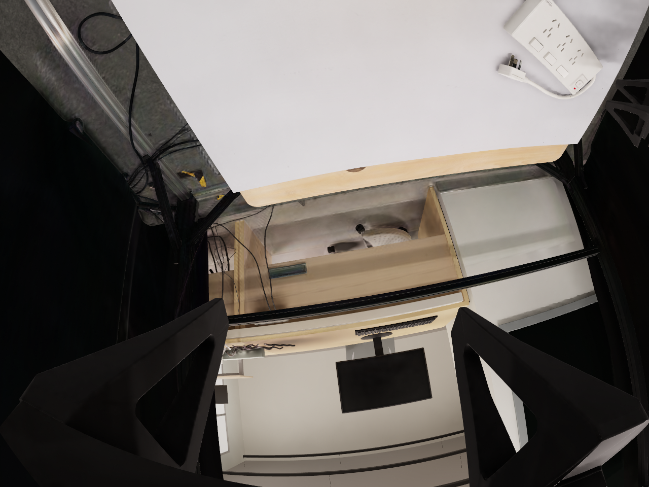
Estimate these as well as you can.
Operator: Tell me the distance from the viewpoint to the white power strip at pixel x=552, y=38.
Robot: 0.30m
Operator: Which is further off, the surface at x=285, y=109 or the surface at x=600, y=202?
Robot: the surface at x=600, y=202
Operator: Roughly how far is the surface at x=627, y=261 from the white power strip at pixel x=552, y=38 in the actual scene?
Robot: 1.57m
Operator: how much deeper in the frame is the surface at x=409, y=194 than the surface at x=41, y=90
Robot: 1.06m
Operator: Quick one: the surface at x=85, y=39 or the surface at x=627, y=261, which is farther out from the camera?
Robot: the surface at x=627, y=261
